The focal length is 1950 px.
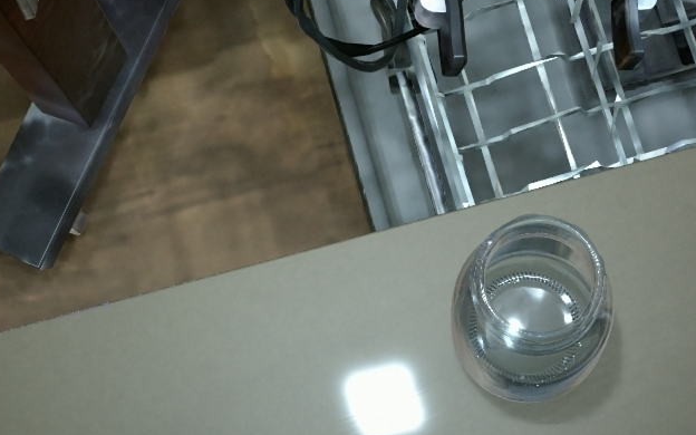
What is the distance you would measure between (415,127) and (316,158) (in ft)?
2.178

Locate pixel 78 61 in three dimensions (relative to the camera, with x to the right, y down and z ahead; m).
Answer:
(-0.240, -0.139, 1.730)

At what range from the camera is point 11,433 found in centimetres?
99.7

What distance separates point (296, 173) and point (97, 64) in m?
0.261

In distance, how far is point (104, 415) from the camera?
99.6cm

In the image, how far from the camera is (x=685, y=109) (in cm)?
176.8

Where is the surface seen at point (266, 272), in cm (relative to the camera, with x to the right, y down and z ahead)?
(-4.2, 2.9, 100.6)

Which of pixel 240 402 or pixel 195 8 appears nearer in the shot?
pixel 240 402

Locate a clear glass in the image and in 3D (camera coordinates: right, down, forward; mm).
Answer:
[537,336], at (80, 50, 824)

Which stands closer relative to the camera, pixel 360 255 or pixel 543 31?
pixel 360 255

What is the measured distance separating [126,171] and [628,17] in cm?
106.0

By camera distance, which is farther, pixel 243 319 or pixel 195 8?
pixel 195 8

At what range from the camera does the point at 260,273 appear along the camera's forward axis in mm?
1006

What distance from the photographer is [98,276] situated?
1.945 m

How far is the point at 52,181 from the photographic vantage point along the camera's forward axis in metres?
1.875

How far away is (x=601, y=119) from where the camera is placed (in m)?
1.769

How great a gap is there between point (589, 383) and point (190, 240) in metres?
1.003

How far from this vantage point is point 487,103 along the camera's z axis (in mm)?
1772
